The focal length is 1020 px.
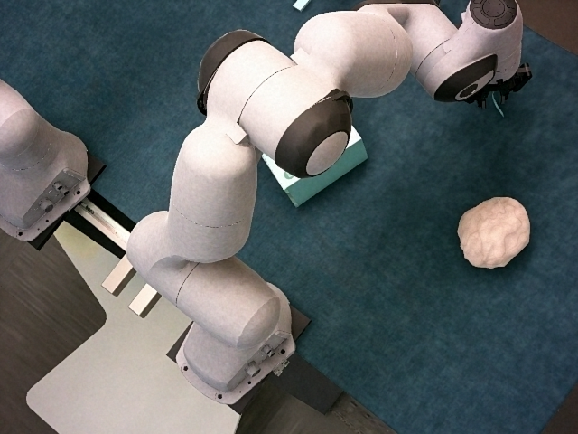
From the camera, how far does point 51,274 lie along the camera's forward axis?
2.701 m

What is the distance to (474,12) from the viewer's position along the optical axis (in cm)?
147.9

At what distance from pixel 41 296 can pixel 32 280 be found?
50 millimetres

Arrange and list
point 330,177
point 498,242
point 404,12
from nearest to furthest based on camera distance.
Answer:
point 404,12
point 498,242
point 330,177

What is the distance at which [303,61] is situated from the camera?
1.250m

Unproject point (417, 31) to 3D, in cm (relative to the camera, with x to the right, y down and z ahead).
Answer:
(19.3, -27.8, 152.4)

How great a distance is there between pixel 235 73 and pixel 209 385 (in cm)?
70.3

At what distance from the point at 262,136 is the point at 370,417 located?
1.368 m

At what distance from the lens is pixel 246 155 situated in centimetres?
124.2

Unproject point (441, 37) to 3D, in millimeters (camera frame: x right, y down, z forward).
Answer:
(226, -267, 1514)

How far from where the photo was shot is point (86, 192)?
190.6cm

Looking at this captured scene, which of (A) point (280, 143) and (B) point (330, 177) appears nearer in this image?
(A) point (280, 143)

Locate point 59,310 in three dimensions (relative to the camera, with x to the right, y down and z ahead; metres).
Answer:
(-0.602, 0.245, 2.668)

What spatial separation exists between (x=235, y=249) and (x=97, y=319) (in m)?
1.381

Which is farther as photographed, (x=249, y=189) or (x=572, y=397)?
(x=572, y=397)

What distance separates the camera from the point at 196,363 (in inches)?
67.54

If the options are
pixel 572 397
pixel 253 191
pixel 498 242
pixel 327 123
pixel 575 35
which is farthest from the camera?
pixel 575 35

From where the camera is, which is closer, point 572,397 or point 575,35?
point 572,397

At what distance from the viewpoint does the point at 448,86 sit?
150.8 centimetres

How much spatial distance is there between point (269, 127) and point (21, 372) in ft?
5.443

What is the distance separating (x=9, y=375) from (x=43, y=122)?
1076 millimetres

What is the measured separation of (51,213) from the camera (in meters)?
1.908

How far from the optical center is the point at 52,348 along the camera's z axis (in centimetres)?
264.2
